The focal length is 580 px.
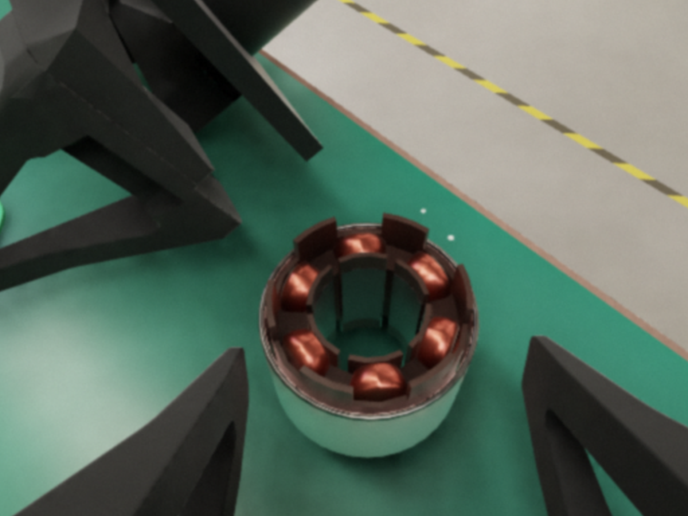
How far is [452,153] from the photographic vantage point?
1181mm

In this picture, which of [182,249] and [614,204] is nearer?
[182,249]

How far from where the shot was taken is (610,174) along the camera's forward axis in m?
1.147

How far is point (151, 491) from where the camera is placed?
0.071 m

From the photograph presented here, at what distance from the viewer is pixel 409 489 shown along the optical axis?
0.134 meters

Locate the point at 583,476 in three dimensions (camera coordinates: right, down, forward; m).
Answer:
(0.043, 0.039, 0.104)

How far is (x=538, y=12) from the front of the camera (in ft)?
4.701

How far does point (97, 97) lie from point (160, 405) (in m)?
0.076

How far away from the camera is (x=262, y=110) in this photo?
133 mm

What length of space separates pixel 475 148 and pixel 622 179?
0.964ft

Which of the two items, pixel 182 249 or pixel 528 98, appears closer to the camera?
pixel 182 249

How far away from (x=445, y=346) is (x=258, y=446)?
56 mm

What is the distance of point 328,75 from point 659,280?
0.799 metres

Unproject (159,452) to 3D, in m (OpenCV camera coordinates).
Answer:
(-0.025, 0.026, 0.079)

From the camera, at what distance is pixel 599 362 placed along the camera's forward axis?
15.0cm

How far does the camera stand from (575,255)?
104.4 cm

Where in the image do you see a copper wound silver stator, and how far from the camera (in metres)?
(341,280), 0.129 metres

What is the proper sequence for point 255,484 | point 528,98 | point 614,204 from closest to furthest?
point 255,484
point 614,204
point 528,98
